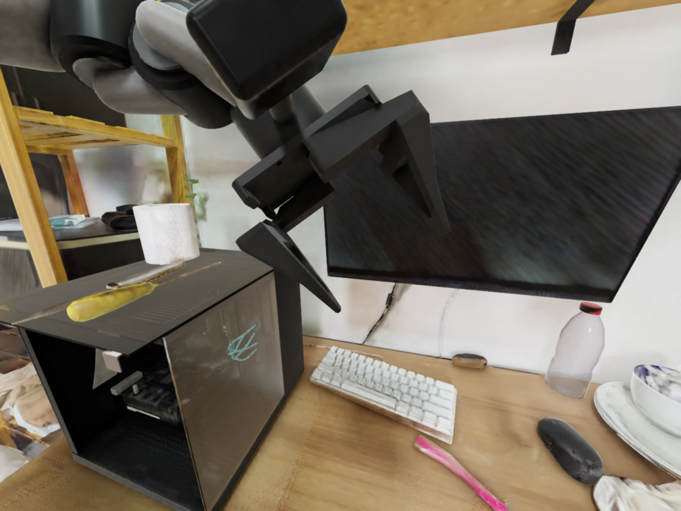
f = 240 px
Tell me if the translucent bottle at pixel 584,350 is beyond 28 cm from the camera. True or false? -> true
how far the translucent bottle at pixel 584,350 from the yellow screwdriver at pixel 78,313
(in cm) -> 77.5 cm
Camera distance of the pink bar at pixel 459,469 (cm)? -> 36.6 cm
